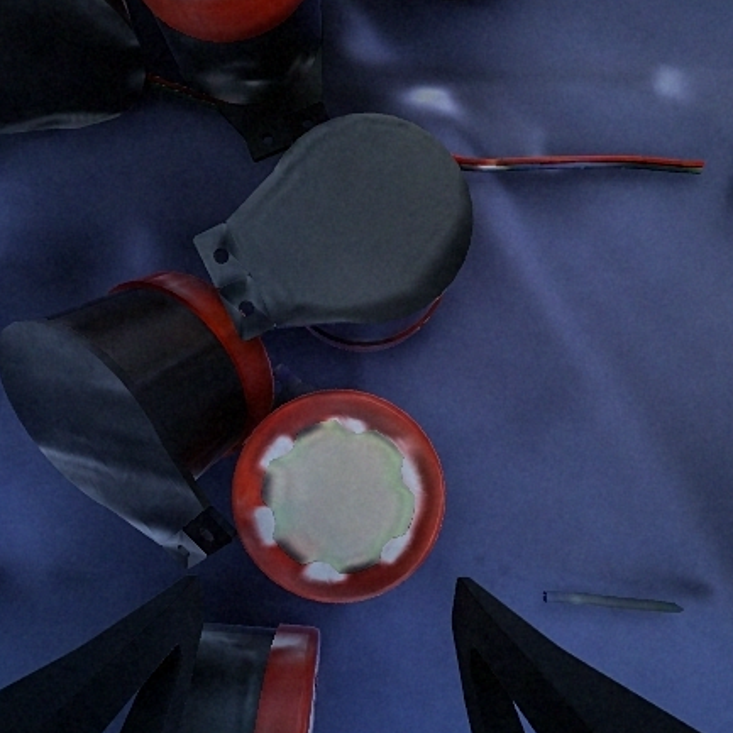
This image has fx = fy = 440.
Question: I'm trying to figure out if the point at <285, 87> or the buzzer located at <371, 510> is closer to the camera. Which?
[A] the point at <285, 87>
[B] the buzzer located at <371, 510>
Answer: [B] the buzzer located at <371, 510>

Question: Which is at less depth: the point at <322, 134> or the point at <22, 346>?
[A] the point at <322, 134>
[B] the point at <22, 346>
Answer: [B] the point at <22, 346>

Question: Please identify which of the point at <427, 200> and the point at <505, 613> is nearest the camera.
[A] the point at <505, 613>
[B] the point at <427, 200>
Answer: [A] the point at <505, 613>

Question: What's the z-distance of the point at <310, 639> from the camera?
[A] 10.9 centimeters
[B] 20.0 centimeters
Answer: [A] 10.9 centimeters

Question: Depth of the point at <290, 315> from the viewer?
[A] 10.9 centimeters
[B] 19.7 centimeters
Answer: [A] 10.9 centimeters

